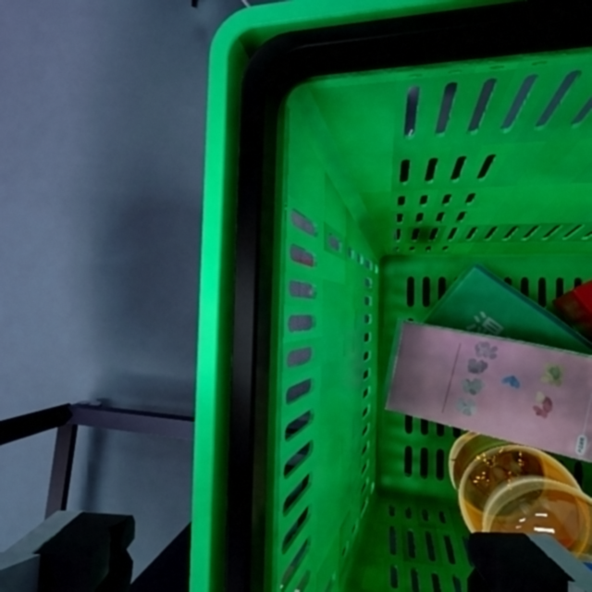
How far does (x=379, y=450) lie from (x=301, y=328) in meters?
0.726

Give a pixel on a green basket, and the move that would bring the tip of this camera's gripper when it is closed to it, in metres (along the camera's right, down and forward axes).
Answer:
(332,153), offset (0.015, -0.115, 0.089)

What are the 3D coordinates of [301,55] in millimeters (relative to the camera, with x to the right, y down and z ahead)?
(2, -72, 118)

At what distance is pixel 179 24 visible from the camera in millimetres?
1171

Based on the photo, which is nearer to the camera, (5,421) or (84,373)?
(5,421)

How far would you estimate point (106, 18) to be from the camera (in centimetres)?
122.9

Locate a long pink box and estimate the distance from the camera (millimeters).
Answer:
[484,366], 204 millimeters

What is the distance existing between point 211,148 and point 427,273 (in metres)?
0.233

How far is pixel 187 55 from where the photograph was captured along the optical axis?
1159 mm

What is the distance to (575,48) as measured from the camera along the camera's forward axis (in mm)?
114

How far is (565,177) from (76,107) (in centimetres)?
143.1

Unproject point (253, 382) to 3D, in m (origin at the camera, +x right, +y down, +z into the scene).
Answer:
(-0.012, 0.025, 0.114)

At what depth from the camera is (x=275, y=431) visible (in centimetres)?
12.8

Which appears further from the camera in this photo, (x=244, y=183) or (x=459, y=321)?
(x=459, y=321)

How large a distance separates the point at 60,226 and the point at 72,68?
0.502m

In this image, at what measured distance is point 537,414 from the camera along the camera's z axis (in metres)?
0.199

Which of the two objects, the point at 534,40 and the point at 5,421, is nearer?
the point at 534,40

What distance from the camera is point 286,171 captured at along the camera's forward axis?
0.132 meters

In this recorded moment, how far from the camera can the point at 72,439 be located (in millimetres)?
1039
